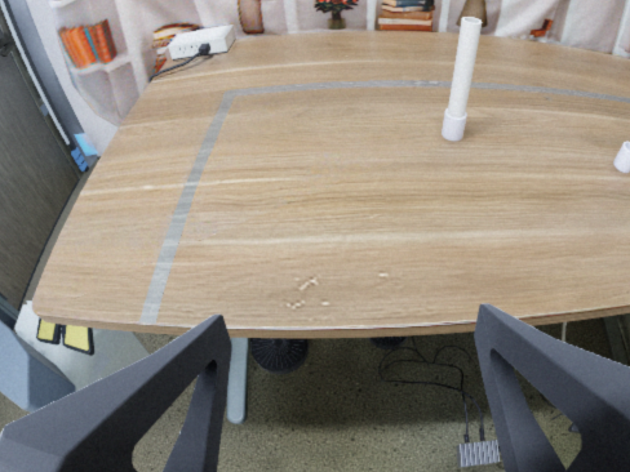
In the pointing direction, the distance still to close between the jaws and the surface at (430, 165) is 0.415 meters.
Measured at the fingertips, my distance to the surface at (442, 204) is 0.384 meters.
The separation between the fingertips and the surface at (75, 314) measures 0.449 meters.
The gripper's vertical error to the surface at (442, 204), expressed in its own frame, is 0.111 meters down.
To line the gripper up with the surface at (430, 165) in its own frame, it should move 0.114 meters to the right and 0.080 meters down.
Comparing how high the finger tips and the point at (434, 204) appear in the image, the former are lower.
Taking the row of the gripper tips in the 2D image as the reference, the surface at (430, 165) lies above it.
